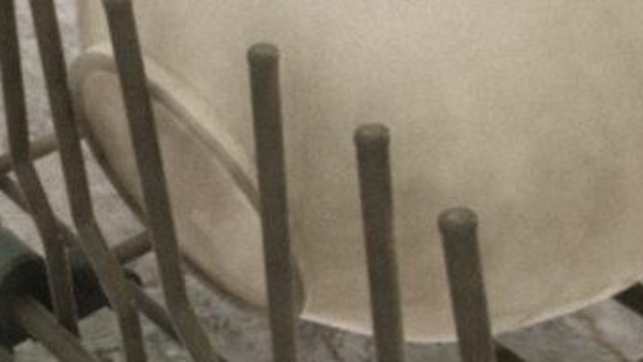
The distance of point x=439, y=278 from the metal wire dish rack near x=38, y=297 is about 92 mm.
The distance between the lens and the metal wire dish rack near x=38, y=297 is 256 mm.
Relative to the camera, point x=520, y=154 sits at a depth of 181 mm.
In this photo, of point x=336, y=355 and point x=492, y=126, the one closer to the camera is point x=492, y=126.
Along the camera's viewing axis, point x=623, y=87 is 181 mm out.
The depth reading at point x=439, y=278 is 195 mm.
